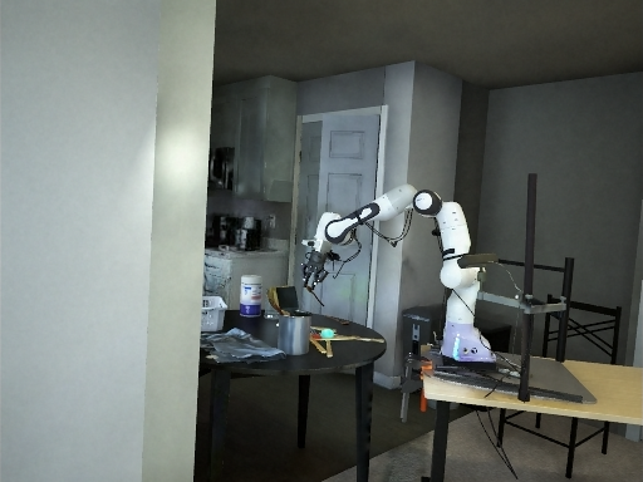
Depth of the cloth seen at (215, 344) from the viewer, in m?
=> 2.08 meters
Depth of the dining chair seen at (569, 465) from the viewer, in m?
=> 2.74 meters
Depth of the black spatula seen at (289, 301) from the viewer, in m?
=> 2.03 meters
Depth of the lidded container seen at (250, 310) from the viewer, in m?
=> 2.71 meters
